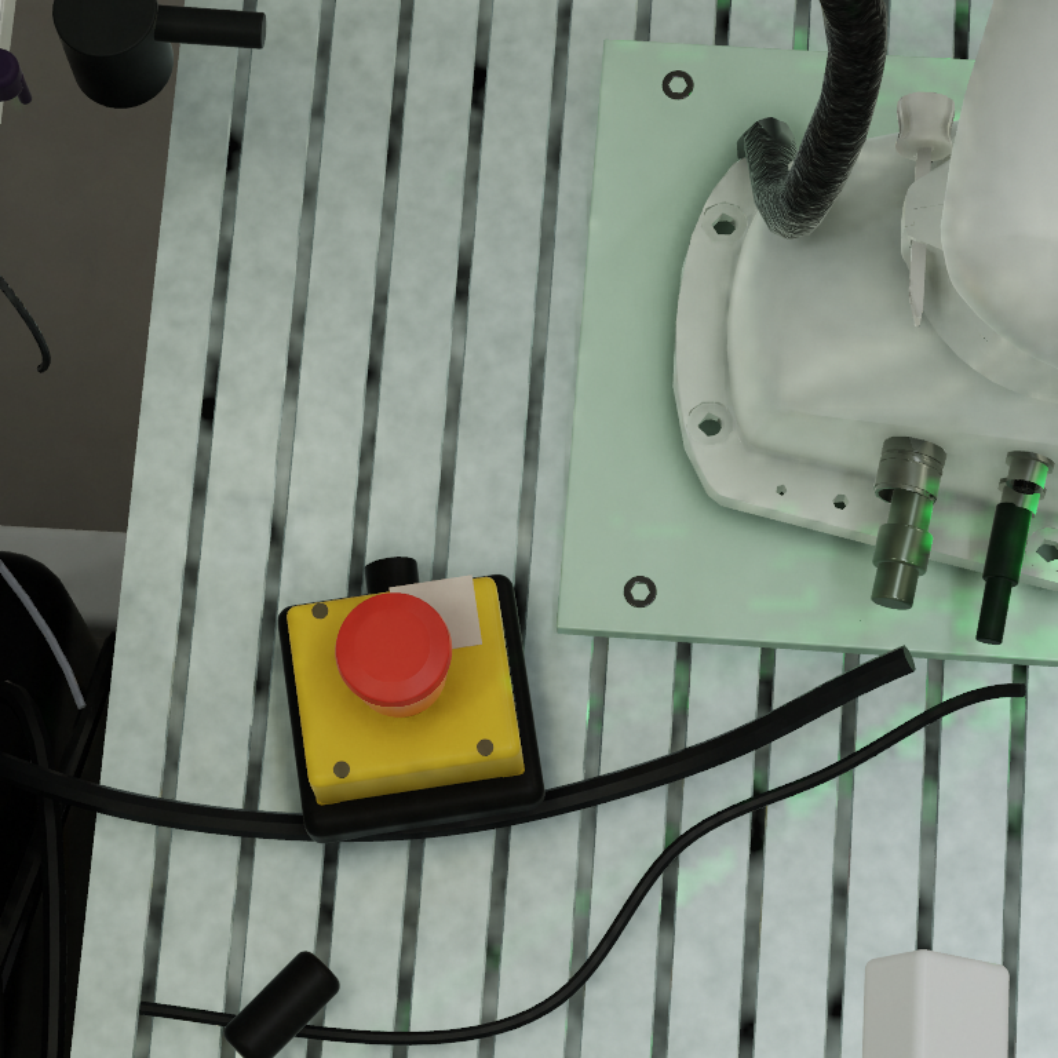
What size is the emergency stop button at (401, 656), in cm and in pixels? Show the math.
True size ≈ 10.1 cm
Endpoints: (386, 558), (427, 826)
Size in the image = √((427 − 386)² + (826 − 558)²) = 271 px
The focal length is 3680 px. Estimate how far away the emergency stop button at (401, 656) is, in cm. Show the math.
Depth = focal length × true size ÷ size in the image = 3680 × 10.1 ÷ 271 = 137.2 cm
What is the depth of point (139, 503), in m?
1.387
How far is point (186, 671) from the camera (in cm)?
136.9
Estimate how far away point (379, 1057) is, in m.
1.321
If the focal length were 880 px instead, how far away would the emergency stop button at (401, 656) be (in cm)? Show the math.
Depth = focal length × true size ÷ size in the image = 880 × 10.1 ÷ 271 = 32.8 cm
